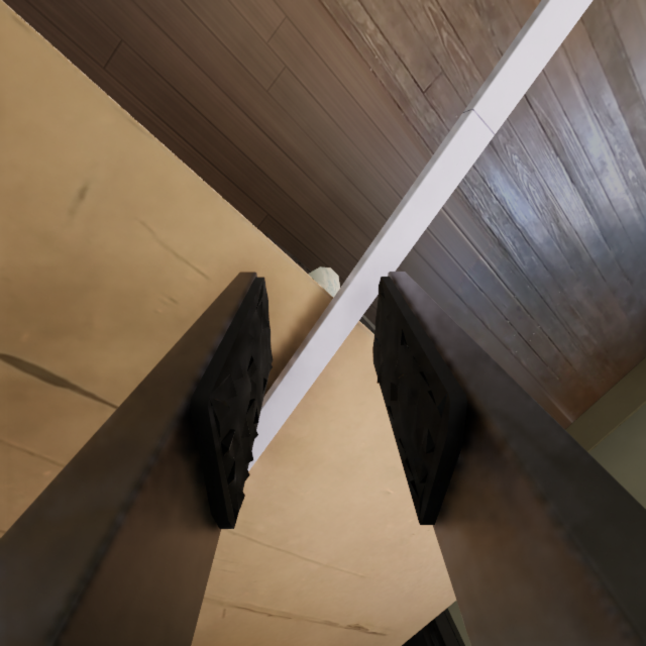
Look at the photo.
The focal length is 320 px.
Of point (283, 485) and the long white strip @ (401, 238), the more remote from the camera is point (283, 485).
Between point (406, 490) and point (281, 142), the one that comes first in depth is point (406, 490).
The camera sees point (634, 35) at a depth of 85cm.
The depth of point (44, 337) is 9cm.
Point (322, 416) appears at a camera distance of 12cm.
